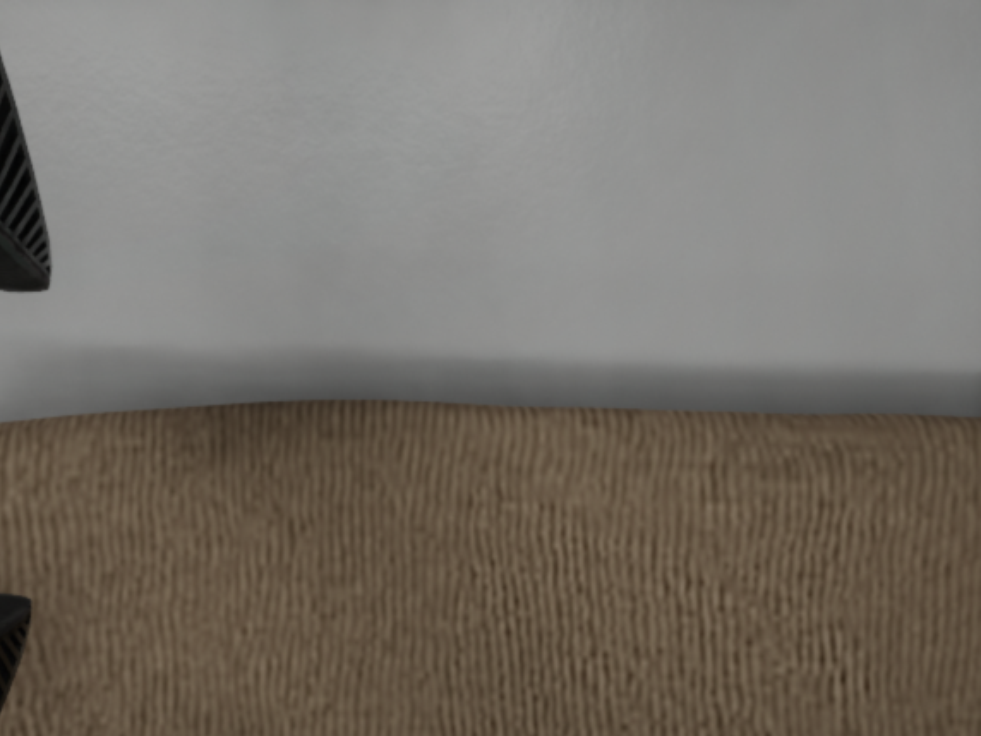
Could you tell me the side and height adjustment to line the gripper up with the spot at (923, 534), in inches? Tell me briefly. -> Shift 6.2 inches to the right and 0.6 inches down.
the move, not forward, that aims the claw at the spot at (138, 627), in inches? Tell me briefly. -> Shift 0.4 inches to the right and 1.4 inches down.
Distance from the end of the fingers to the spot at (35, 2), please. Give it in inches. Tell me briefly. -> The fingertips are 4.4 inches from the spot at (35, 2).
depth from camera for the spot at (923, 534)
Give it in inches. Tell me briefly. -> Somewhere near 8.3 inches.
